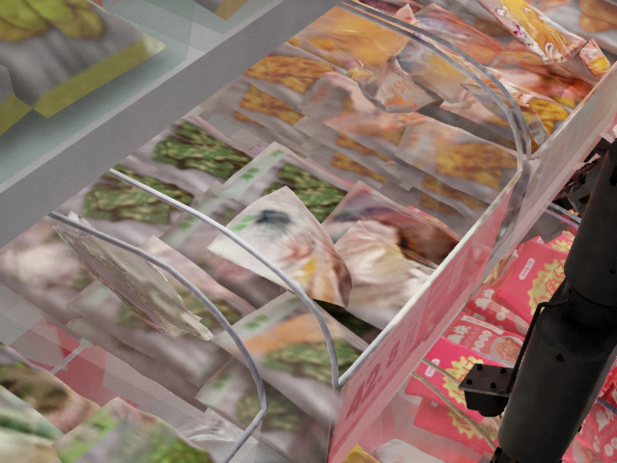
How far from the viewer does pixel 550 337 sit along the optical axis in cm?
70.5

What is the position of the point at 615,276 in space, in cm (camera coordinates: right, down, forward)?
(16.4, 2.4, 68.8)

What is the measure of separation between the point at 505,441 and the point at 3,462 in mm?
297

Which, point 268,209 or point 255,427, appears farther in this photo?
point 268,209

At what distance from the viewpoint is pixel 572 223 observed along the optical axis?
111.3 centimetres

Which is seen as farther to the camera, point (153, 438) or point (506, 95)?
point (506, 95)

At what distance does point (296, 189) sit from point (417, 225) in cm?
8.4

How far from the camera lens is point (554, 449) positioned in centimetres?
74.3

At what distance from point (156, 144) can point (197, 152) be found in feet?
0.092

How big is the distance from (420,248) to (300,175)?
101 mm

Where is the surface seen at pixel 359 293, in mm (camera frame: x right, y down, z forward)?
(30, 37, 775)

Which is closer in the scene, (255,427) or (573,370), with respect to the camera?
(255,427)

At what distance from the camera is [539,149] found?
2.750ft

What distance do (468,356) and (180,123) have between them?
14.37 inches

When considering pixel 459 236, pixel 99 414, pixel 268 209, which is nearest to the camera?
pixel 99 414

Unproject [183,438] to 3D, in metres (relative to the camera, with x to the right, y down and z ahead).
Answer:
(-0.063, 0.104, 0.649)

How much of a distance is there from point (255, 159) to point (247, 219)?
0.411 feet

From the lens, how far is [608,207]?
0.670 m

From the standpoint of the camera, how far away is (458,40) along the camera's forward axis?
1.027 m

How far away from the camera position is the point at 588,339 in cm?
70.9

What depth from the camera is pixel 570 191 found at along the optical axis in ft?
3.737

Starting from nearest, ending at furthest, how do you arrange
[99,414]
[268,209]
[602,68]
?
[99,414]
[268,209]
[602,68]

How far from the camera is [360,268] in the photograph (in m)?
0.790
